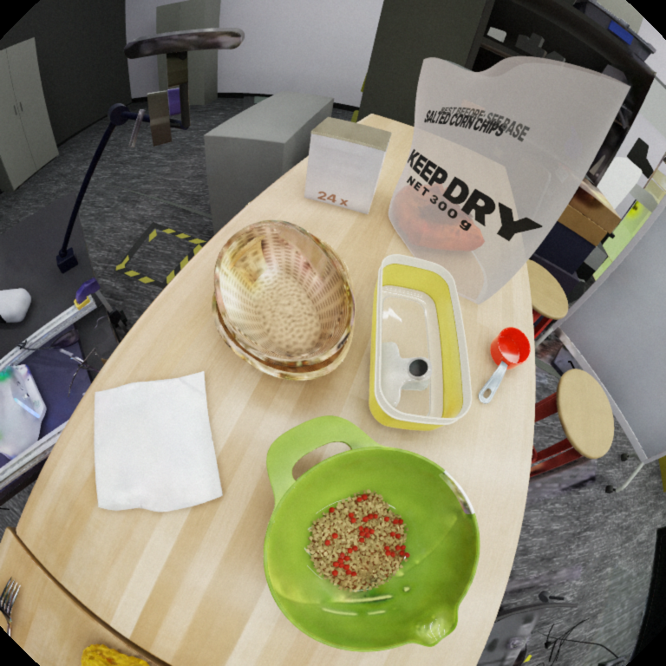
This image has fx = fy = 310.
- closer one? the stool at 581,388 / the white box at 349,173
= white box
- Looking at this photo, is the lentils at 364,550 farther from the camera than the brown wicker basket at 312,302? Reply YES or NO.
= NO.
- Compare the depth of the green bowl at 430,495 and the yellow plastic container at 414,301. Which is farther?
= yellow plastic container
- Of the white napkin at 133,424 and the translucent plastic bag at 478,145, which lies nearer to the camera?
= white napkin
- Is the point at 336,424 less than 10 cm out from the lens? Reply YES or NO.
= NO.
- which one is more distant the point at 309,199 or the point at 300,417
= point at 309,199
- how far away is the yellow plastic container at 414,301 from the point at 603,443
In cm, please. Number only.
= 94.7
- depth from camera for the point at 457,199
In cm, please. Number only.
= 40.7
